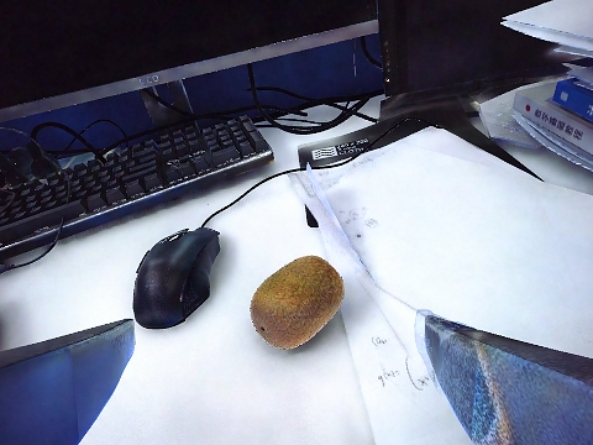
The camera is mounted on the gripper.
**Question:** Does the black keyboard at 232,148 lie farther from the camera than the spot at pixel 370,186? Write 1 for yes and 0 for no.
**Answer:** 1

**Question:** Does the brown kiwi at 273,313 lie farther from the camera than the black mouse at 188,263? Write 1 for yes and 0 for no.
**Answer:** 0

**Question:** Does the spot at pixel 140,69 lie farther from the camera than the spot at pixel 414,422? Write 1 for yes and 0 for no.
**Answer:** 1

**Question:** Does the spot at pixel 174,284 lie farther from the camera than the spot at pixel 67,84? Write 1 for yes and 0 for no.
**Answer:** 0

**Question:** Compute the depth of the spot at pixel 215,35 in camera coordinates.
**Answer:** 44.7 cm

**Question:** Say the depth of the spot at pixel 455,142.
**Answer:** 45.2 cm

